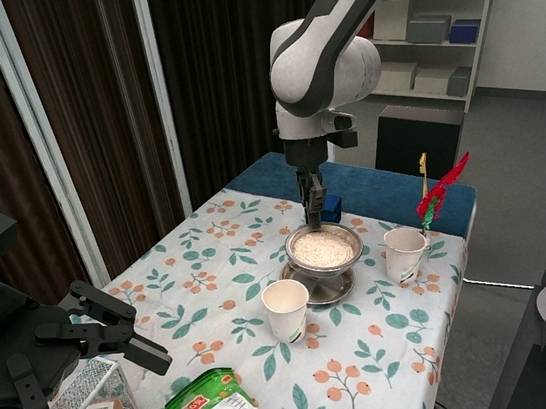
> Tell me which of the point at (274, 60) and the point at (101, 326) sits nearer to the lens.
the point at (101, 326)
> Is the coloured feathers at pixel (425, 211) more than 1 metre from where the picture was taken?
nope
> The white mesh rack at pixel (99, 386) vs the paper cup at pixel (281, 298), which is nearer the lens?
the white mesh rack
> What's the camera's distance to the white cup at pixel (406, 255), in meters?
around 0.689 metres
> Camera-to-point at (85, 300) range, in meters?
around 0.331 metres
